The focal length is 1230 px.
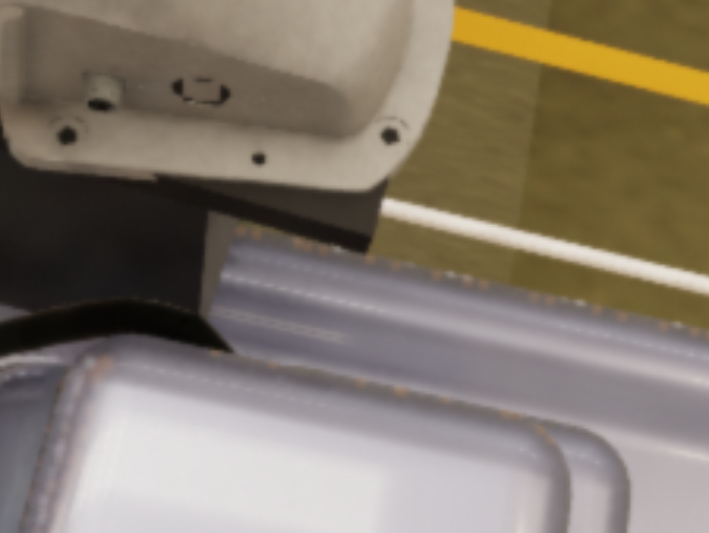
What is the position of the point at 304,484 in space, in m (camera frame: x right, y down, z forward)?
(-0.019, 0.081, 0.457)

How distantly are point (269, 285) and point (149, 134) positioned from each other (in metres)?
0.370

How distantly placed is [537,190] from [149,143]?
0.891 m

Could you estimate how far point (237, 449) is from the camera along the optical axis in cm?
45.8

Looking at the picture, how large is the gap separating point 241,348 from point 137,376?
1.319 ft

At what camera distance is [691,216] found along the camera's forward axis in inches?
53.45

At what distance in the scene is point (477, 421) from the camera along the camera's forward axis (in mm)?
482

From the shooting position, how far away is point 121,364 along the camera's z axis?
464 mm

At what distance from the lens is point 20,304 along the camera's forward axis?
2.670ft

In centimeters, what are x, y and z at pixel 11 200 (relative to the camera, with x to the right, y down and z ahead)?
(-17.5, -3.4, 61.9)

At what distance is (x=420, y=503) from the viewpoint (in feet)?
1.513

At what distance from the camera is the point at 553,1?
1418 millimetres

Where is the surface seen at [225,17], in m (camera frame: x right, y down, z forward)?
(-0.046, -0.089, 0.435)

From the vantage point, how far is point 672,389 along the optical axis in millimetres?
882

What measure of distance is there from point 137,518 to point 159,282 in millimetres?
259

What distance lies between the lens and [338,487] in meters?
0.459
